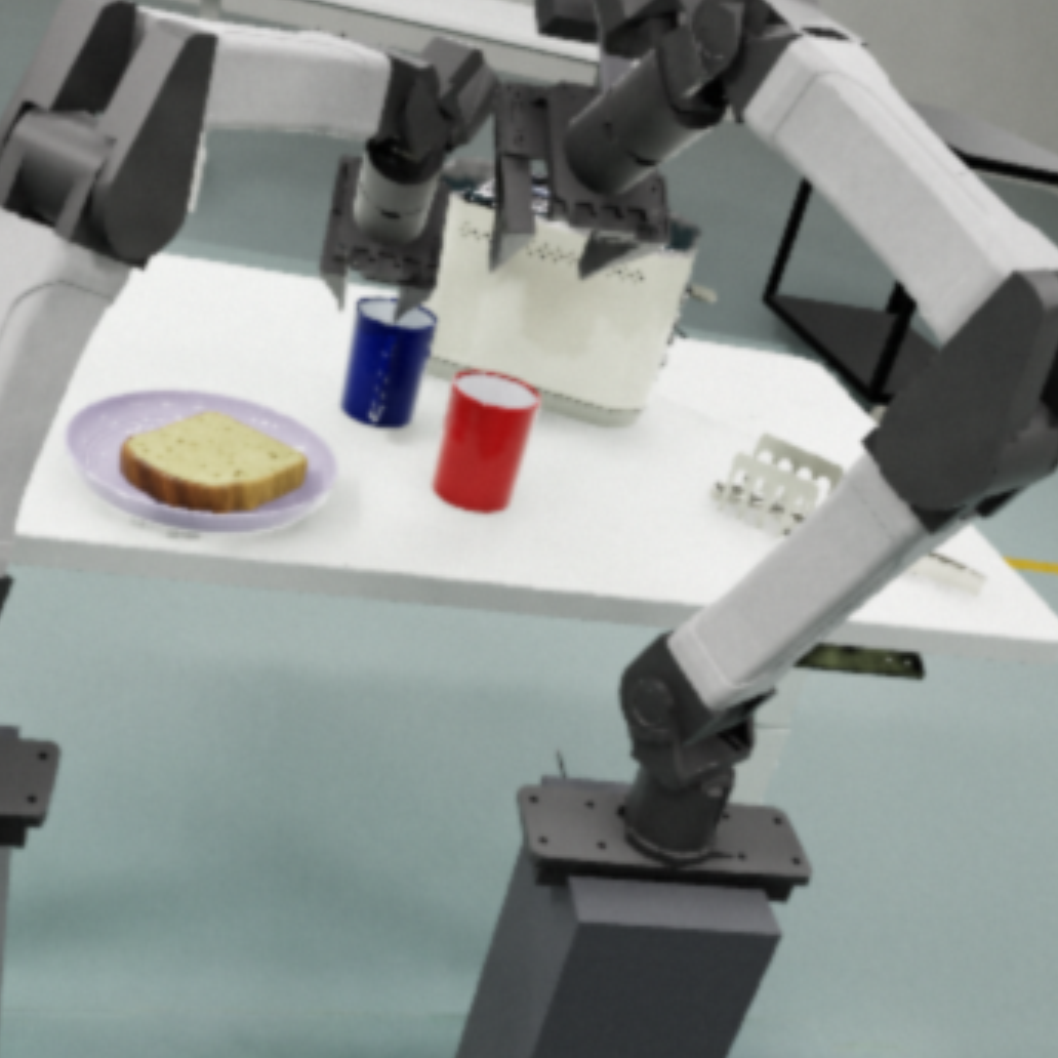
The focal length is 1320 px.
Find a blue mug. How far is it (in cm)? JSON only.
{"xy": [389, 367], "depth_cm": 107.6}
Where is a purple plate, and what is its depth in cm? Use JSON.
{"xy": [93, 469], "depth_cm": 95.4}
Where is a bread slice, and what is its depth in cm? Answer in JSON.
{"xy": [189, 462], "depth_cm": 94.9}
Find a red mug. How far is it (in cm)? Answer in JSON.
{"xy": [478, 429], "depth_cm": 100.7}
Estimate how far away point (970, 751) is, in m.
2.41
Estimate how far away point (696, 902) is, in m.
0.87
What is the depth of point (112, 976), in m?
1.55
